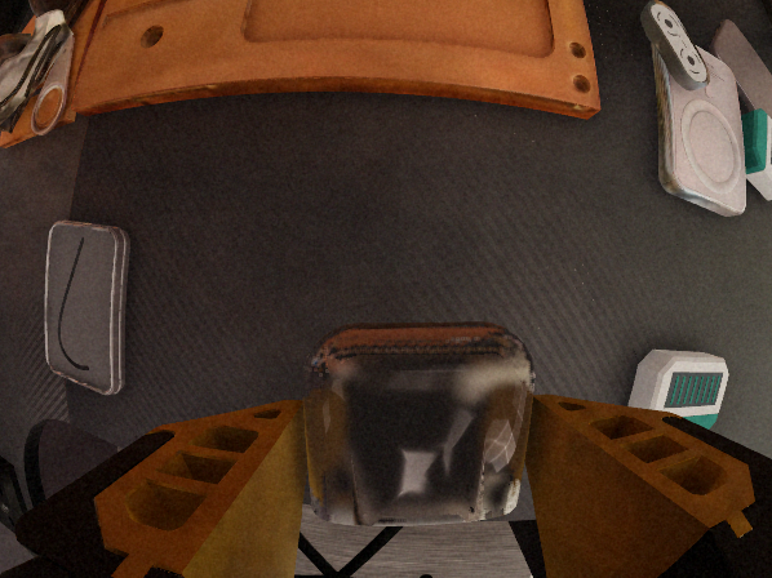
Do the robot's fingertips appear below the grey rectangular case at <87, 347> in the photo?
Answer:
yes
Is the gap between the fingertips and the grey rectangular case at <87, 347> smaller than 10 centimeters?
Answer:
no
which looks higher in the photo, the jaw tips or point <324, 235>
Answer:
point <324, 235>
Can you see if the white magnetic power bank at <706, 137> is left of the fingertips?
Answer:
no
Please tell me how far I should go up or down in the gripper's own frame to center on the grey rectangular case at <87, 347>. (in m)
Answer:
0.028 meters down
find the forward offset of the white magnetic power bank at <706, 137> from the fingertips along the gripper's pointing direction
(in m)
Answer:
0.085 meters
